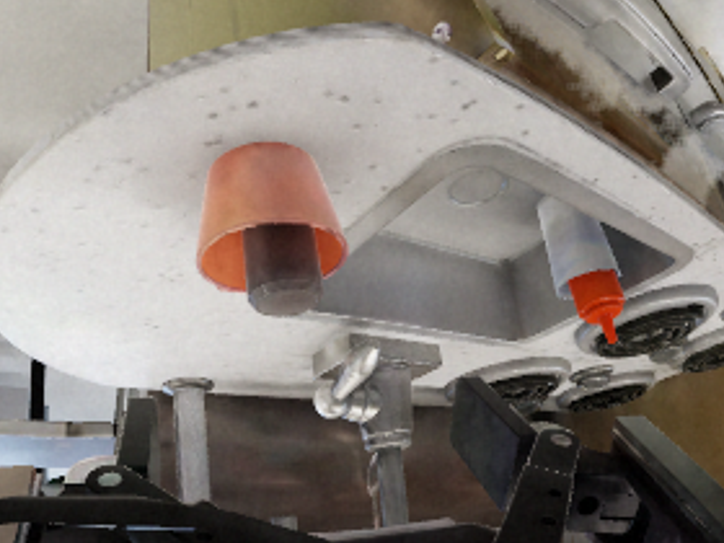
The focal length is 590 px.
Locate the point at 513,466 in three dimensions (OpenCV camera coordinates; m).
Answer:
(0.038, 0.044, 0.134)

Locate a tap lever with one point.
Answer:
(345, 404)

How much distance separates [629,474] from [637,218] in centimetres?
23.0

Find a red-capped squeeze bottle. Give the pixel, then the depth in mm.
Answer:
(603, 288), 367 mm

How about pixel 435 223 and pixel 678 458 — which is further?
pixel 435 223

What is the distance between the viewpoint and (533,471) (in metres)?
0.103

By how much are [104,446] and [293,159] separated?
1.037 metres

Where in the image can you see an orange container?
(231, 205)

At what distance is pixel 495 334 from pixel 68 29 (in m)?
0.701

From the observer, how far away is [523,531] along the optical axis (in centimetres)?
8.6

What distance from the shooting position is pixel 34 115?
33.88 inches

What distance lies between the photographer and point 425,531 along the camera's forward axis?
94 millimetres

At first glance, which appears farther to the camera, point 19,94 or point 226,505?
point 19,94

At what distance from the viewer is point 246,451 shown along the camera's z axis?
19.56 inches

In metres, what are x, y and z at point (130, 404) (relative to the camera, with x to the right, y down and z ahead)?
(-0.056, 0.032, 0.134)

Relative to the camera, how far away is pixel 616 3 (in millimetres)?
336

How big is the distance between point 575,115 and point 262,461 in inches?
15.45

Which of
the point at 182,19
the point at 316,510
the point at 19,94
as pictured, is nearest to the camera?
the point at 316,510

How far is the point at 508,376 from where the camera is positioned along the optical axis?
53.1 cm

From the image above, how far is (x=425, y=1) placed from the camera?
237mm
